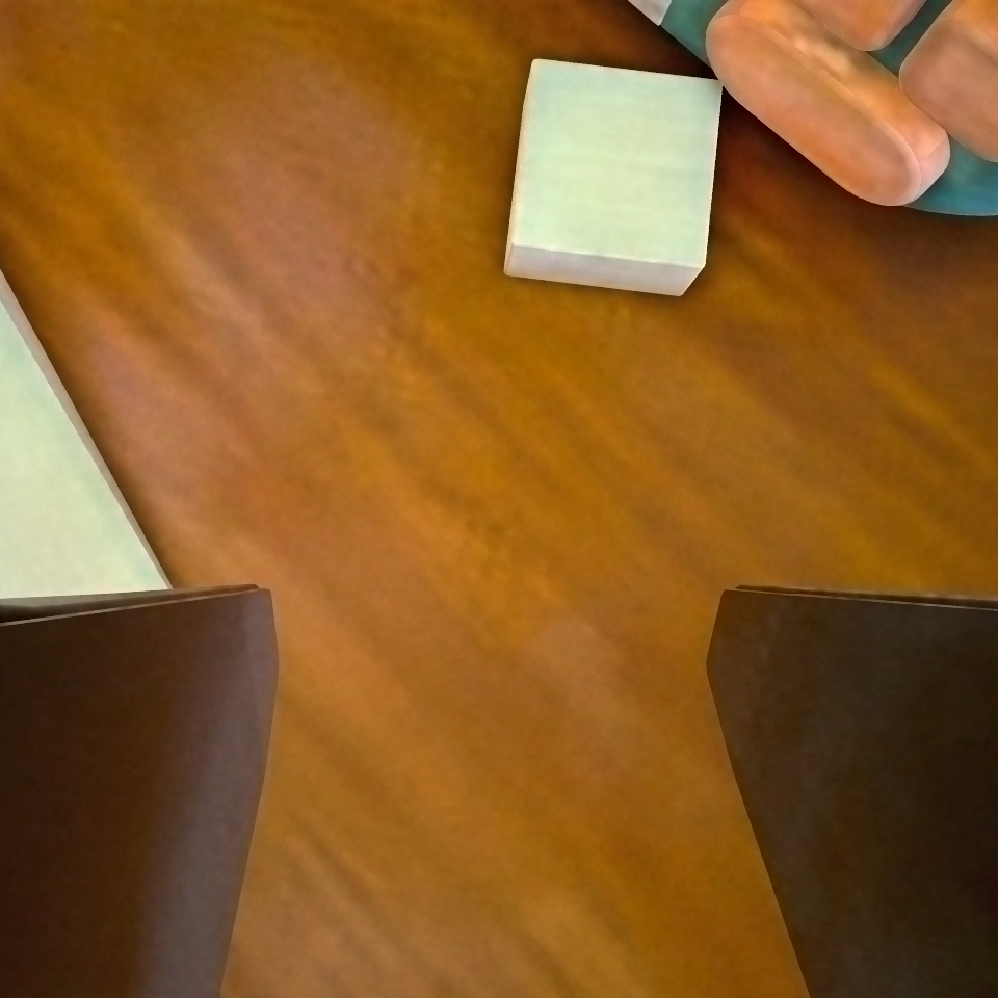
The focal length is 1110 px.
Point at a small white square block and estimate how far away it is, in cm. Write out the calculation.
Position in the image: (601, 155)
Edge pixels: (602, 286), (627, 69)
Size in the image = √((627 - 602)² + (286 - 69)²) = 218 px
Physical size ≈ 3.2 cm
Distance = focal length · physical size / size in the image = 1110 · 3.2 / 218 = 16.3 cm
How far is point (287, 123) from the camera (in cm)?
18.2
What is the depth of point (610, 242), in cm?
16.5
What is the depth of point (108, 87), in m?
0.183
